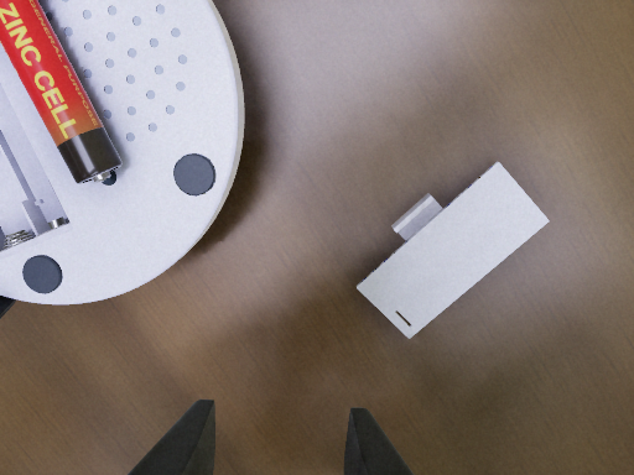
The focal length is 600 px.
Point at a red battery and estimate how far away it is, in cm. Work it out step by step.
Location: (61, 114)
Endpoints: (32, 101), (77, 77)
Apparent size = √((77 − 32)² + (101 − 77)²) = 51 px
Actual size ≈ 1.0 cm
Depth = focal length × actual size / apparent size = 600 × 1.0 / 51 = 11.8 cm
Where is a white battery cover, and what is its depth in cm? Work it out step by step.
Location: (493, 208)
Endpoints: (373, 304), (517, 183)
Apparent size = √((517 − 373)² + (304 − 183)²) = 188 px
Actual size ≈ 5.3 cm
Depth = focal length × actual size / apparent size = 600 × 5.3 / 188 = 16.9 cm
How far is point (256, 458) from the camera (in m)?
0.192
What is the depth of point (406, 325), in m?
0.178
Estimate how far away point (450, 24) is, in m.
0.160
